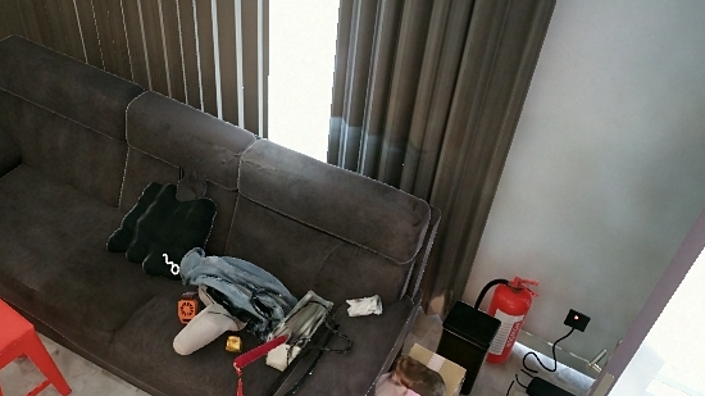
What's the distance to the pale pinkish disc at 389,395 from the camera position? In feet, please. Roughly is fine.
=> 8 ft
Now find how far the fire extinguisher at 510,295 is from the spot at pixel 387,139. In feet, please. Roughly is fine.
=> 3 ft
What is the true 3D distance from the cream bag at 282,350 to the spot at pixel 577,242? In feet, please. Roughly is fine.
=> 4 ft
